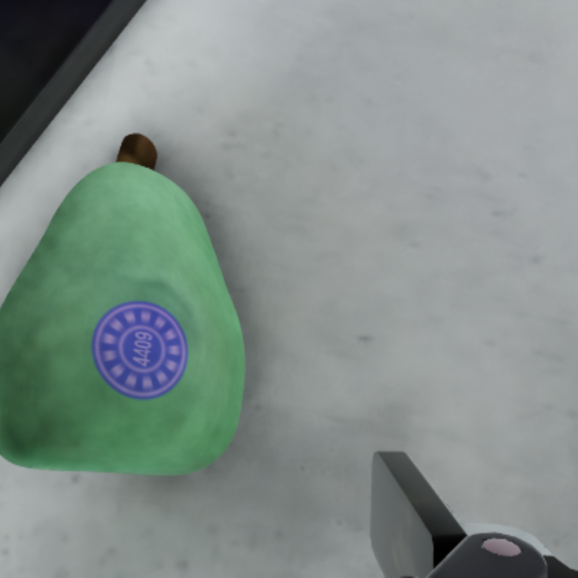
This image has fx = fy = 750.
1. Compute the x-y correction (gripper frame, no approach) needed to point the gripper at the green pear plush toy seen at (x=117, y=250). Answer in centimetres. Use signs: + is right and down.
[-1.1, -4.9]
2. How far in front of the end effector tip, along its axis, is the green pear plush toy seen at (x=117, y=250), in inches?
0.3
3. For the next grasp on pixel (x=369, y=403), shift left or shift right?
right
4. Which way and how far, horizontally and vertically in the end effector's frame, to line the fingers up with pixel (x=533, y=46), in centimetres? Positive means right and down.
[9.7, -9.9]
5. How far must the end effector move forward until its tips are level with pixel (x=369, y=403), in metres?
0.036
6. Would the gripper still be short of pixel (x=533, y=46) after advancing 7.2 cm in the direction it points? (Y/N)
N.
